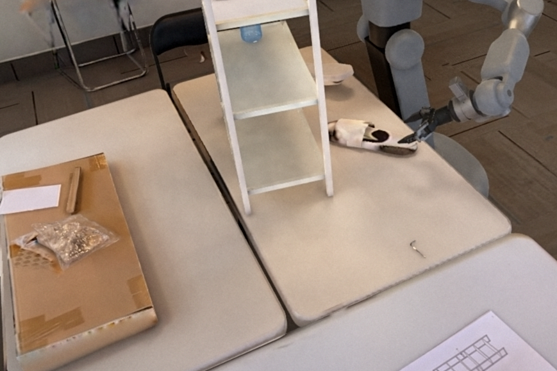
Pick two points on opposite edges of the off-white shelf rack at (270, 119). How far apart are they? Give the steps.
Physical size ≈ 25.9 cm
Opposite edges: (216, 74), (321, 53)
Size in pixels = sqrt((321 - 216)^2 + (74 - 53)^2) = 107 px
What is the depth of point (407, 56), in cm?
220.1
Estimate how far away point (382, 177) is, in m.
1.847
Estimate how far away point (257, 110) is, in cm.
160.1
